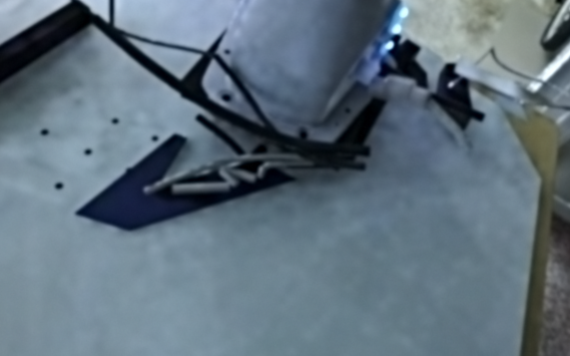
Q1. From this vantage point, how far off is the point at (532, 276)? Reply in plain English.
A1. 44.6 cm.

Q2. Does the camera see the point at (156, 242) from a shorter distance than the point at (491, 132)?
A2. Yes.

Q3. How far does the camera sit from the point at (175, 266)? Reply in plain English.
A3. It's 40.4 cm away.

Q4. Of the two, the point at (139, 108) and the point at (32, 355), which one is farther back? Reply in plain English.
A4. The point at (139, 108), I'd say.

